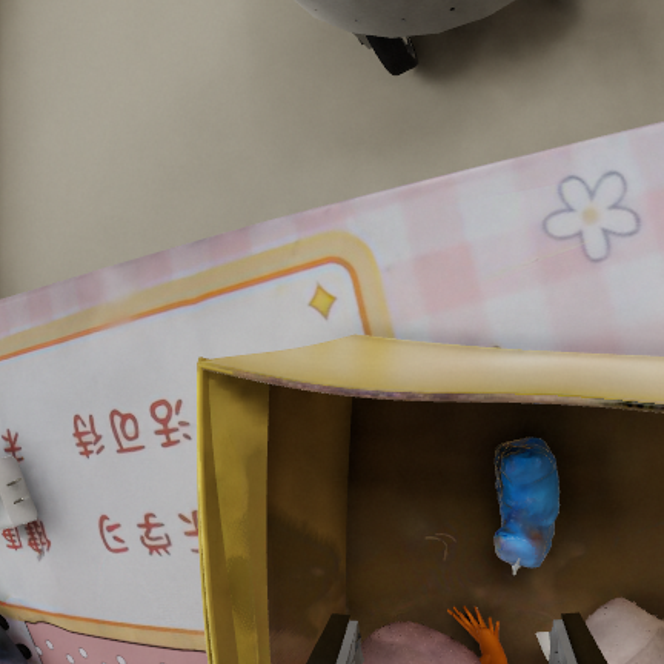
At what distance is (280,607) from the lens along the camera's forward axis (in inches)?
8.55

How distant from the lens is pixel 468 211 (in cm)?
24.6

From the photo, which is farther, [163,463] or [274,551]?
[163,463]

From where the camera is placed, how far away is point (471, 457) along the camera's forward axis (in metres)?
0.251

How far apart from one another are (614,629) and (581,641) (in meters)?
0.113

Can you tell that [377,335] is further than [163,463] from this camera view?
No

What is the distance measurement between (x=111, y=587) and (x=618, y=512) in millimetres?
307

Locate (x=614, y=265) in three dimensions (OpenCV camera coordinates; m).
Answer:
(0.113, -0.025, 0.223)

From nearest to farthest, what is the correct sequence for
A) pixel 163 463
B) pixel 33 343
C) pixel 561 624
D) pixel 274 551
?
pixel 561 624 → pixel 274 551 → pixel 163 463 → pixel 33 343

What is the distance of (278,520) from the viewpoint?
21.5 centimetres

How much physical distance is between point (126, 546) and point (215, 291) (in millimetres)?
174

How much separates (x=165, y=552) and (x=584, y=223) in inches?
11.28

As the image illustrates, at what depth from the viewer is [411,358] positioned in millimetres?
209

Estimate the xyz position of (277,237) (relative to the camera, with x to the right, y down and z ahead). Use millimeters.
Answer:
(-26, -44, 284)

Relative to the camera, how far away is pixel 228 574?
181mm

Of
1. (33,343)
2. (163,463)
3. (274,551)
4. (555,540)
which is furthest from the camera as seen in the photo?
(33,343)

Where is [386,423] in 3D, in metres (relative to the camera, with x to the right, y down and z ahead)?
(0.023, 0.041, 0.265)

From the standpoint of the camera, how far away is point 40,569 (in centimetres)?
38.9

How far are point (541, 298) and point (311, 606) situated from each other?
0.165m

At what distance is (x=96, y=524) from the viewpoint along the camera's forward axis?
355mm

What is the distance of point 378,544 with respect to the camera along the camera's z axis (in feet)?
0.893

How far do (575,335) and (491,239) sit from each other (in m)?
0.054
